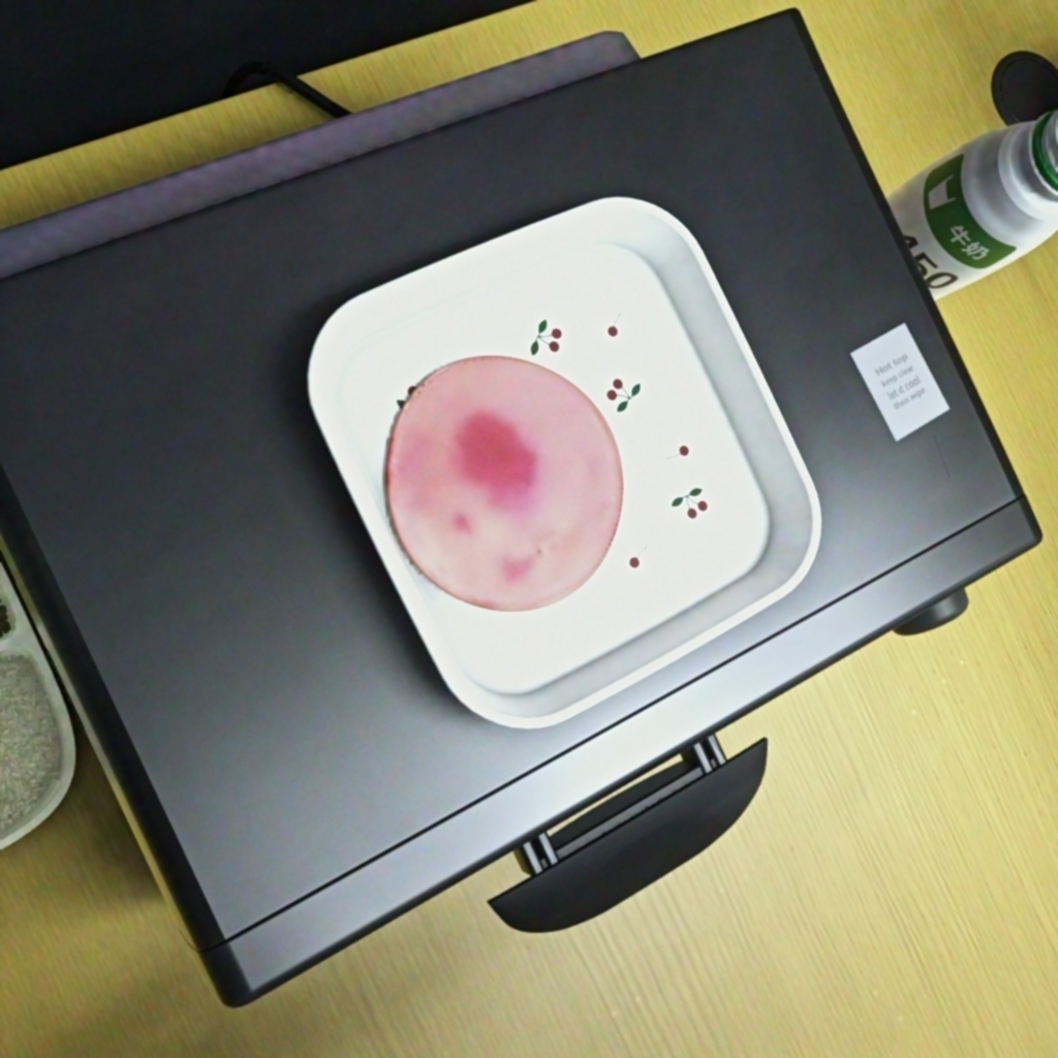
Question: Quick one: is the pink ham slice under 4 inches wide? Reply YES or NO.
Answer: YES.

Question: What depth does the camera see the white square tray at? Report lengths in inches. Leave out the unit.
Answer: 16.4

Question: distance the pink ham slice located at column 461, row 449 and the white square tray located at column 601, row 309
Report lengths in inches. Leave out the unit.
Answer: 2.9

